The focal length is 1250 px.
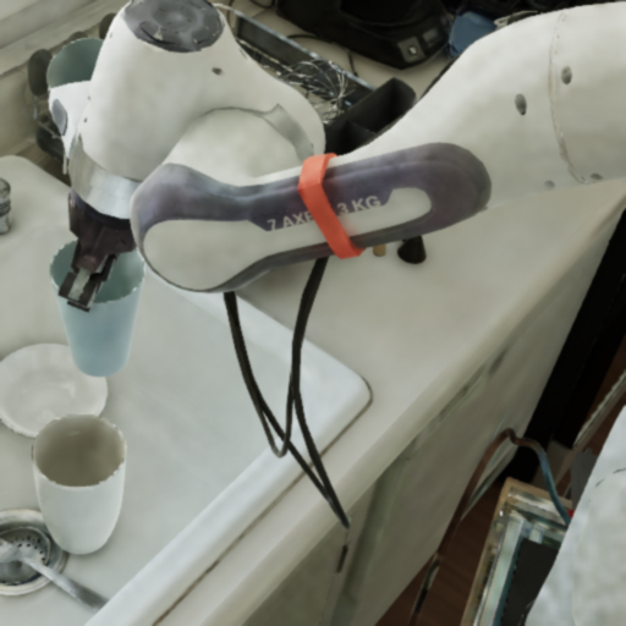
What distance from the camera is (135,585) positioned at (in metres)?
1.124

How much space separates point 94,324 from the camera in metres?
1.164

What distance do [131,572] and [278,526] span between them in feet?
0.782

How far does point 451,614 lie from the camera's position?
2240mm

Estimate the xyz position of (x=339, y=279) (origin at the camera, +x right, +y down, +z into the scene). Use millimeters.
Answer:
(31, -40, 1470)

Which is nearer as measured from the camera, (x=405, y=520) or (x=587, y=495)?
(x=587, y=495)

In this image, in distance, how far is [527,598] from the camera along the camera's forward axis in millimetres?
1306

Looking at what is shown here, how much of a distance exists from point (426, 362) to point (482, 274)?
17.6cm

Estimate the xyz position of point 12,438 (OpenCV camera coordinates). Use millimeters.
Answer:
(-350, 146, 1456)

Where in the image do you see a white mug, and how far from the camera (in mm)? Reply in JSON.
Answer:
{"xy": [81, 471], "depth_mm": 1378}

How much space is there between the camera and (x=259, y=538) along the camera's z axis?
119.7 centimetres

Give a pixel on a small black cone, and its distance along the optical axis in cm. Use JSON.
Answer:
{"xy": [415, 251], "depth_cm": 150.2}

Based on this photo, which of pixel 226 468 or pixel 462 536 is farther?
pixel 462 536

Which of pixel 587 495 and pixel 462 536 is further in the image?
pixel 462 536

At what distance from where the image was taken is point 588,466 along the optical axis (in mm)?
1410

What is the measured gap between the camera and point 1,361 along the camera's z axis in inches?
58.28

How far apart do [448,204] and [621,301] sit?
134.9cm

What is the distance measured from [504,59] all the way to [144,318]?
78.4cm

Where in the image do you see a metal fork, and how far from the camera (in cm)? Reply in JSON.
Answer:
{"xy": [6, 555], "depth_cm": 136.6}

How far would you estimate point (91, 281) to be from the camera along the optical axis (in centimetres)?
104.1
